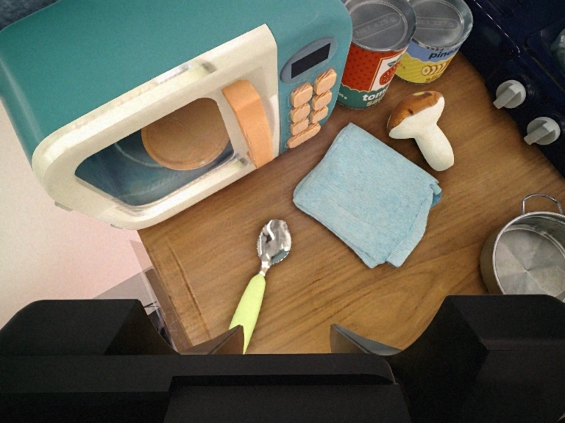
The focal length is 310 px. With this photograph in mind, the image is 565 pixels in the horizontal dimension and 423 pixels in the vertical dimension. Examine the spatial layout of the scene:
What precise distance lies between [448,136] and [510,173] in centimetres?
7.1

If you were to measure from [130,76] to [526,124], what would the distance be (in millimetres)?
368

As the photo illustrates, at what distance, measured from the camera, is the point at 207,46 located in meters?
0.177

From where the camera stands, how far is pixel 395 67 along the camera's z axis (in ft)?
0.959

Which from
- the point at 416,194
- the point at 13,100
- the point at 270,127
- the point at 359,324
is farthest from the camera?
the point at 416,194

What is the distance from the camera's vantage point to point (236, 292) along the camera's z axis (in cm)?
29.9

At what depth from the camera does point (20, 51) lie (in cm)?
17.8

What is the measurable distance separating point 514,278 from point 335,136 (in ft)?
0.720

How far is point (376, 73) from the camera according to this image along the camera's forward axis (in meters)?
0.287

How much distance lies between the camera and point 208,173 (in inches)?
11.56

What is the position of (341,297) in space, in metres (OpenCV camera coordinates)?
(0.056, 0.081, 0.295)

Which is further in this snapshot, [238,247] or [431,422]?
[238,247]

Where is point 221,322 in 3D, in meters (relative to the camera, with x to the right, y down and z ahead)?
(-0.057, 0.103, 0.293)

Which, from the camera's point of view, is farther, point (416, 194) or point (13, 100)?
point (416, 194)

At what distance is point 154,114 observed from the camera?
0.177 metres

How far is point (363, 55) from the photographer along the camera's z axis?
0.269 metres

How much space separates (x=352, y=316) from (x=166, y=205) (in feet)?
0.660
